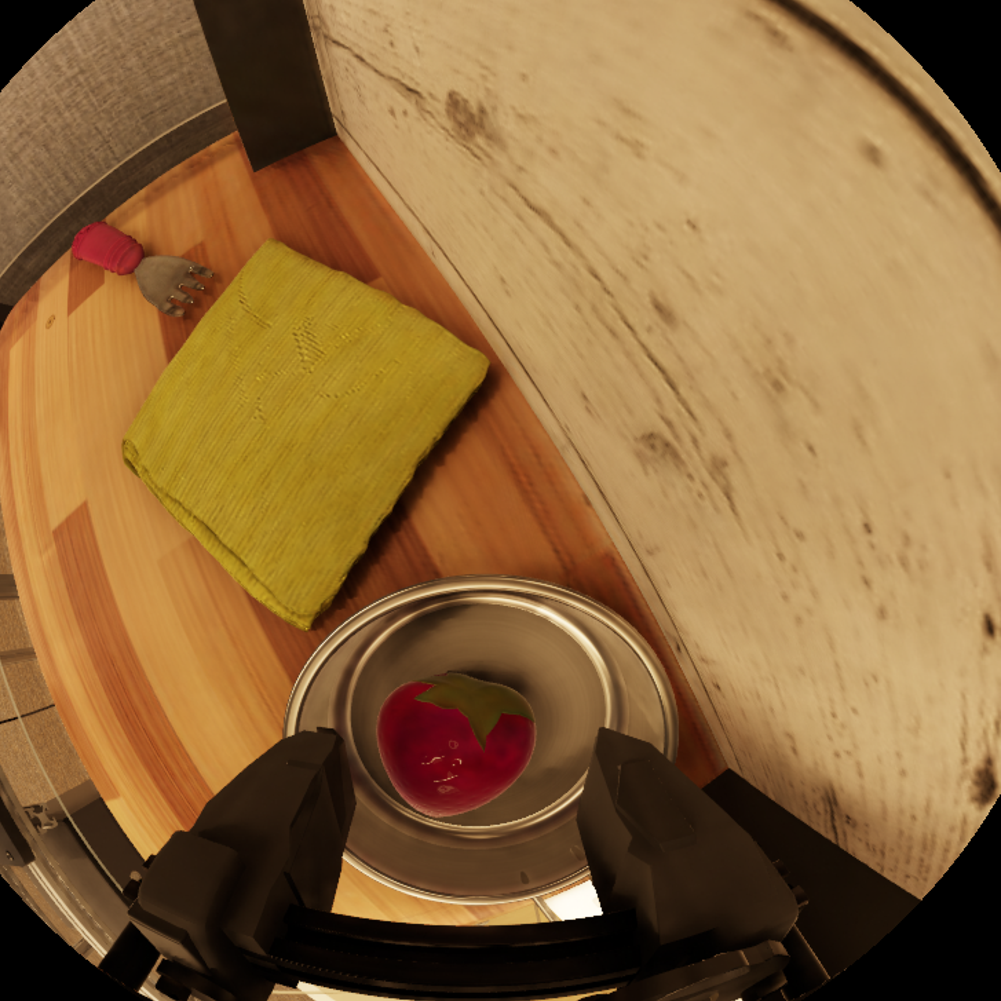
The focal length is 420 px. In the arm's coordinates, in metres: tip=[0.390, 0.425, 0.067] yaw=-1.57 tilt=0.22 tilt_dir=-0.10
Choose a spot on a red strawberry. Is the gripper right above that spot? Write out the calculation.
Red strawberry: at (439, 757)
Spot straight below the gripper: (462, 765)
Gap right in the image ≈ -0.004 m
Gap up in the image ≈ 0.002 m
Image right, in the arm's axes = (cos(yaw), sin(yaw)) = (cos(-1.57), sin(-1.57)) = (0.001, -1.000)
Image up, in the arm's axes = (-sin(yaw), cos(yaw)) = (1.000, 0.001)
Move = gap right × image right + gap up × image up = -0.004 × (0.001, -1.000) + 0.002 × (1.000, 0.001) = (0.002, 0.004) m
Goal = tip + move = (0.390, 0.425) + (0.002, 0.004) = (0.392, 0.429) m
Distance to move = √(0.002² + 0.004²) = 0.004 m
Lined up (within 0.02 m)? 0.004 < 0.02, so yes
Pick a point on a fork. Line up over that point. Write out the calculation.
Fork: at (168, 281)
Spot straight below the gripper: (462, 765)
Gap right in the image ≈ -0.127 m
Gap up in the image ≈ 0.155 m
Image right, in the arm's axes = (cos(yaw), sin(yaw)) = (cos(-1.57), sin(-1.57)) = (0.001, -1.000)
Image up, in the arm's axes = (-sin(yaw), cos(yaw)) = (1.000, 0.001)
Move = gap right × image right + gap up × image up = -0.127 × (0.001, -1.000) + 0.155 × (1.000, 0.001) = (0.155, 0.127) m
Goal = tip + move = (0.390, 0.425) + (0.155, 0.127) = (0.545, 0.552) m
Distance to move = √(0.155² + 0.127²) = 0.200 m
Lined up to begin with (within 0.02 m)? 0.200 ≥ 0.02, so no
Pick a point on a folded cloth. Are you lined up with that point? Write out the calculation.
Folded cloth: at (368, 380)
Spot straight below the gripper: (462, 765)
Gap right in the image ≈ -0.028 m
Gap up in the image ≈ 0.097 m
Image right, in the arm's axes = (cos(yaw), sin(yaw)) = (cos(-1.57), sin(-1.57)) = (0.001, -1.000)
Image up, in the arm's axes = (-sin(yaw), cos(yaw)) = (1.000, 0.001)
Move = gap right × image right + gap up × image up = -0.028 × (0.001, -1.000) + 0.097 × (1.000, 0.001) = (0.097, 0.028) m
Goal = tip + move = (0.390, 0.425) + (0.097, 0.028) = (0.487, 0.453) m
Distance to move = √(0.097² + 0.028²) = 0.101 m
Lined up (within 0.02 m)? 0.101 ≥ 0.02, so no
